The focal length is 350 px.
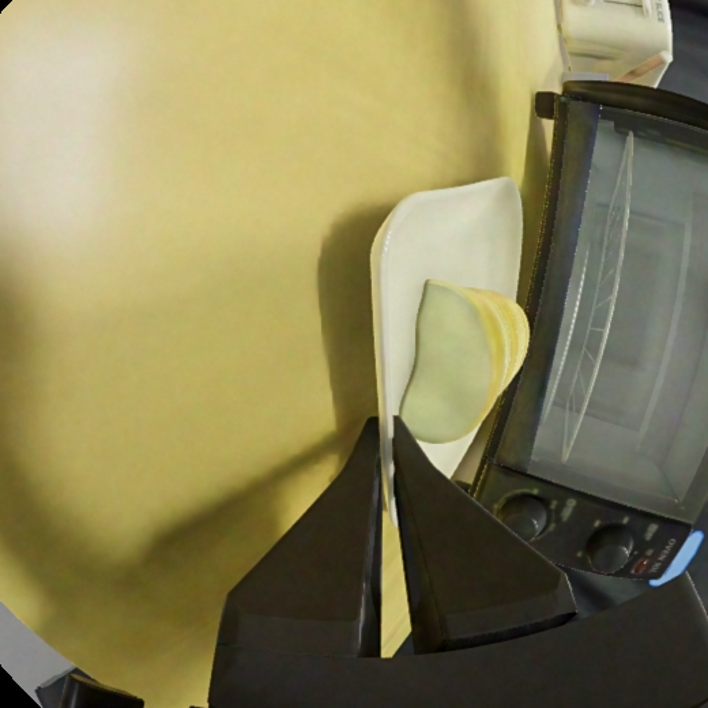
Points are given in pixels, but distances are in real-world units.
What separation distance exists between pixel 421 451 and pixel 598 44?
0.548 meters

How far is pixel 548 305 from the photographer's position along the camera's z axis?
0.200 meters

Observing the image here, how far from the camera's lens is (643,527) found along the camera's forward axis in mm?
160

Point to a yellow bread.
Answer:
(454, 349)

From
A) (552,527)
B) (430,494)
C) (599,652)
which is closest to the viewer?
(599,652)

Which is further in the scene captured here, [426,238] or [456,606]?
[426,238]

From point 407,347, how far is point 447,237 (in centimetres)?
4.1

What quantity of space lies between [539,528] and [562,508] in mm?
22

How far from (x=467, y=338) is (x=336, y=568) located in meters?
0.078

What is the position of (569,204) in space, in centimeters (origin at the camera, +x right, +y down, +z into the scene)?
(14.3, -9.9, 18.3)

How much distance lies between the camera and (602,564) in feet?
0.534

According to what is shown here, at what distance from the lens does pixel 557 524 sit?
0.199 meters

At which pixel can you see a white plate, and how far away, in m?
[444, 225], 0.101 m

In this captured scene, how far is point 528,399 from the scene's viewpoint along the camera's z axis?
212 mm

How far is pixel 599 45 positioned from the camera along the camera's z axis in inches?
9.32

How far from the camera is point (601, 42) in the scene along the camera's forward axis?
0.759 feet

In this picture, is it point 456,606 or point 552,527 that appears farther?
point 552,527

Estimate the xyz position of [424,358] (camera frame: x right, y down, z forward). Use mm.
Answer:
(24, 2, 114)

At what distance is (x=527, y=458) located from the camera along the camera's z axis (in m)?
0.214
